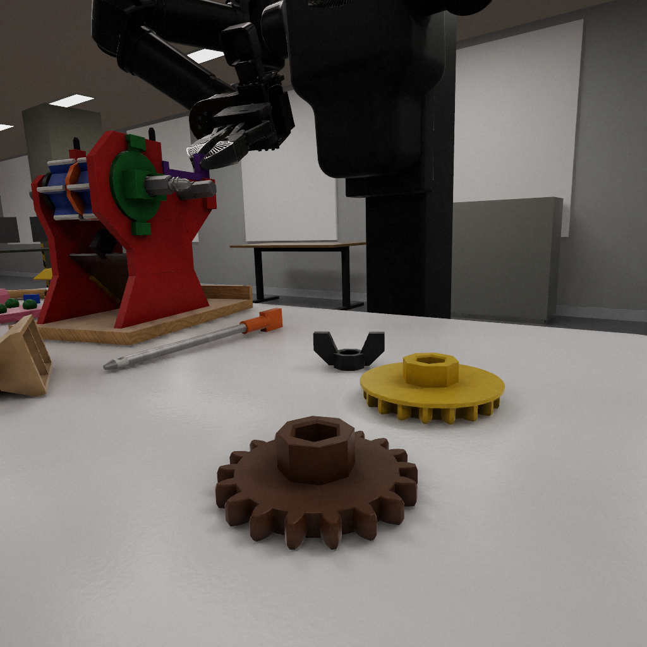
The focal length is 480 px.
Q1. Please estimate how far the gear at <314, 466> lies from the wing nut at <372, 342>. In centimetres, please. Digits only.
A1. 19.8

Q2. How much more remote from the camera is the spindle at <273, 321> than pixel <285, 478>? In centimetres, please. Digits only.
A2. 34.7

Q3. Assess if the gear at <314, 466> is at a larger distance from the camera than the wing nut at <372, 342>.
A3. nope

